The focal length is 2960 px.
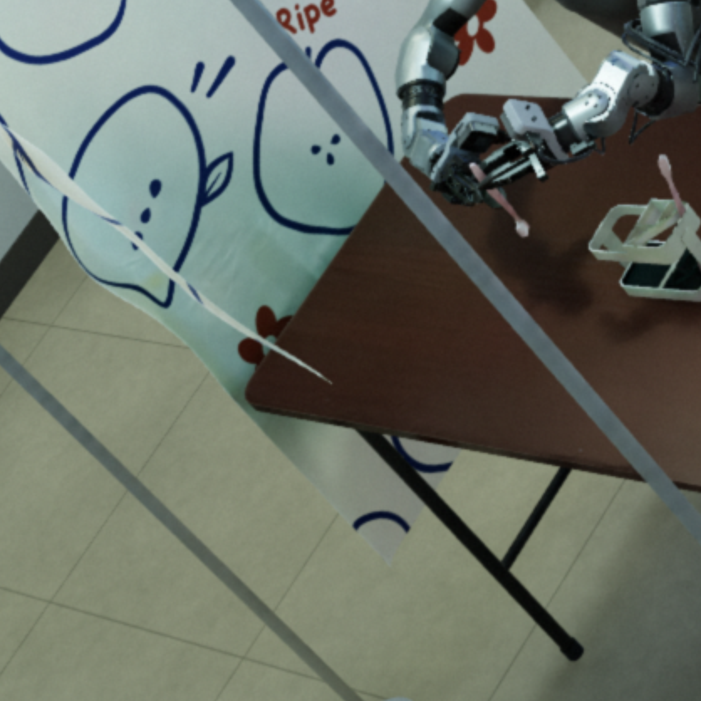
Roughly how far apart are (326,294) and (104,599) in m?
1.358

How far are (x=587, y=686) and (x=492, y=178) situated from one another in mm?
1201

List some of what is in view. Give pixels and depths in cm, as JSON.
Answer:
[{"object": "white toothbrush holder", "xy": [641, 279], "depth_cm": 391.3}]

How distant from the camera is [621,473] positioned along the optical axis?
371.1cm

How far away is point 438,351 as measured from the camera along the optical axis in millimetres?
4099

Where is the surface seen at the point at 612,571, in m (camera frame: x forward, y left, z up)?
(4.746, -0.420, -0.353)

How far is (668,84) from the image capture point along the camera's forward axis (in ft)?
12.200

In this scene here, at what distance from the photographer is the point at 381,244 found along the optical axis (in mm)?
4354

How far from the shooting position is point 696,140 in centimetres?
405.9

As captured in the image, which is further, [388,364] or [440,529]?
[440,529]

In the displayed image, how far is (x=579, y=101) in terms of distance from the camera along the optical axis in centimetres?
365.1

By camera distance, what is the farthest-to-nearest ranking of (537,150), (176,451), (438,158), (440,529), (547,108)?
(176,451) → (440,529) → (547,108) → (438,158) → (537,150)

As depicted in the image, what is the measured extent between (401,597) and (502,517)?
8.60 inches

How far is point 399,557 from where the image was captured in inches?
200.35

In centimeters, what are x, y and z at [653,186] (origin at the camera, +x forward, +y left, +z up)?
(404.9, -41.5, 22.4)

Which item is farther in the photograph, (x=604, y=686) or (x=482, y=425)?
(x=604, y=686)

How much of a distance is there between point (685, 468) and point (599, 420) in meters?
0.472

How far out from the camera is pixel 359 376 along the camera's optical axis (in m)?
4.171
